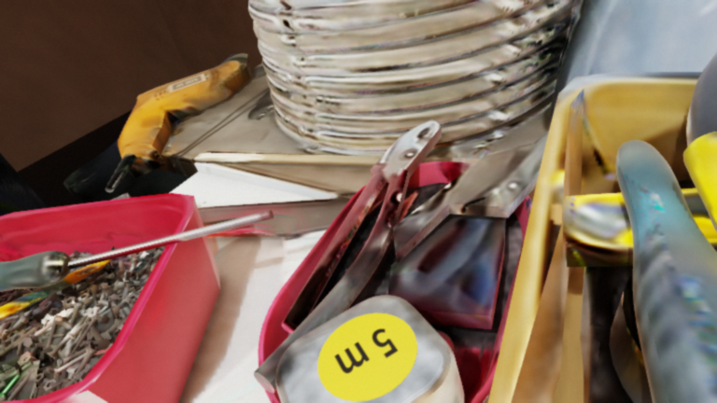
Seen from the camera, pixel <364, 20> lies at a depth of 32.7 centimeters.
Of the two, the metal pliers at <399, 159> and the metal snips at <476, 192>, the one nearest the camera is the metal snips.
Seen from the camera, pixel <648, 273> lies at a depth of 12.1 centimeters.
Between pixel <648, 275> and pixel <560, 170>, the more distant from the lens is pixel <560, 170>.
Pixel <453, 287> has a depth from the camera of 19.3 centimeters.
The distance between the camera and pixel <290, 402> comes out to 13.9 centimeters.
